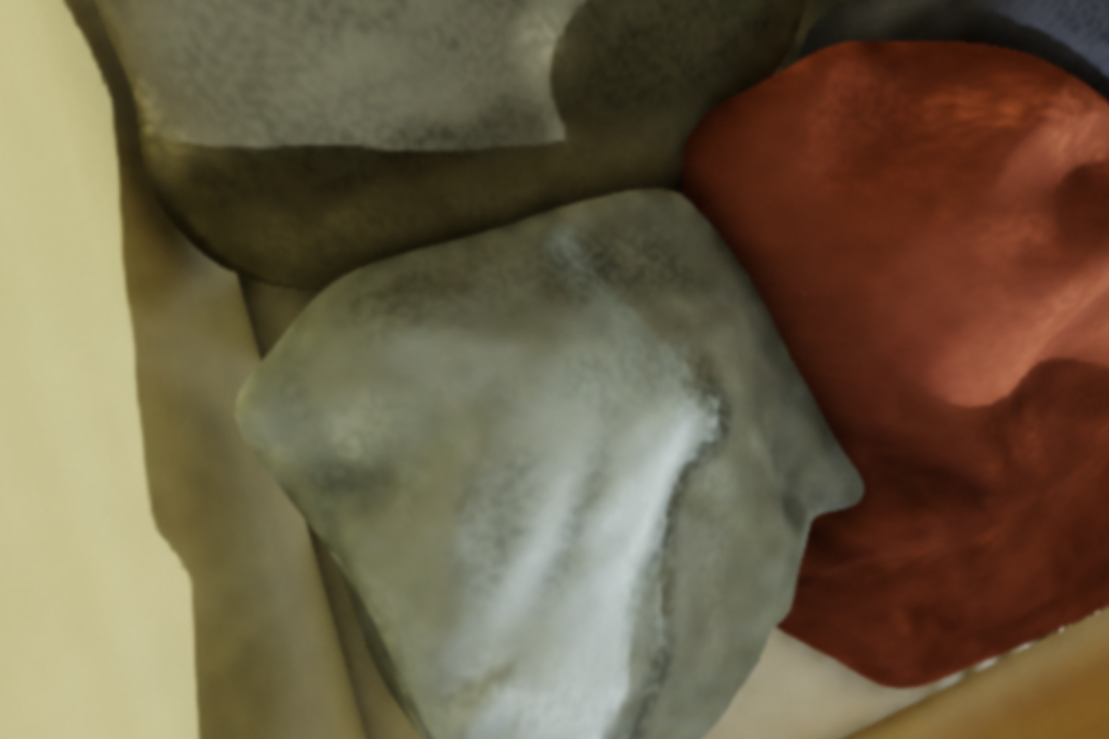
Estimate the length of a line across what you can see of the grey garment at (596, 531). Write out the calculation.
True size ≈ 18.0 cm
Edge pixels: (431, 245), (710, 728)
Size in pixels = √((710 - 431)² + (728 - 245)²) = 558 px
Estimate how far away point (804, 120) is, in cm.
16.6
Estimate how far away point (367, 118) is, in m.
0.16
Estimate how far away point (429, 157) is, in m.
0.18
